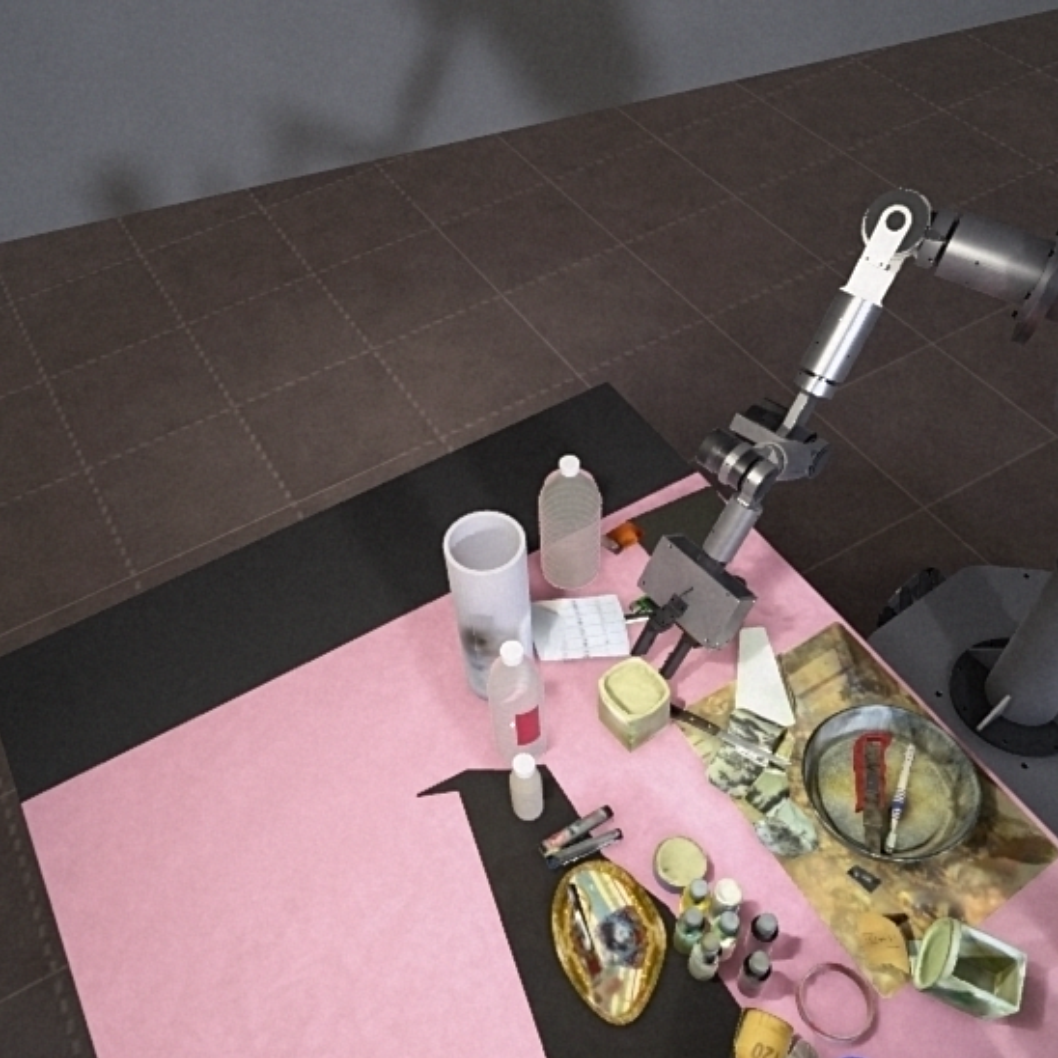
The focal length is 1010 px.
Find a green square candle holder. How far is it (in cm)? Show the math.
Pixel: (960, 974)
Opposite edges: (955, 1007), (988, 933)
Apparent size = sqrt((988 - 955)^2 + (1007 - 933)^2) = 81 px
Real size: about 9.1 cm
Distance from the camera = focal length * real size / apparent size = 1010 * 9.1 / 81 = 113.5 cm
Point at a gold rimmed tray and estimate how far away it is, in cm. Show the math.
Pixel: (620, 958)
Opposite edges: (574, 867), (644, 1007)
Apparent size = sqrt((644 - 574)^2 + (1007 - 867)^2) = 157 px
Real size: about 18.6 cm
Distance from the camera = focal length * real size / apparent size = 1010 * 18.6 / 157 = 119.7 cm
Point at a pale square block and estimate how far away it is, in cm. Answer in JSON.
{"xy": [632, 701], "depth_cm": 133.1}
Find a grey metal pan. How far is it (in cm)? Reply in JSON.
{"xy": [831, 777], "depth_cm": 132.9}
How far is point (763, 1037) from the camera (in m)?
1.097
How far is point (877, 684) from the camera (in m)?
1.408
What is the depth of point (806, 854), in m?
1.274
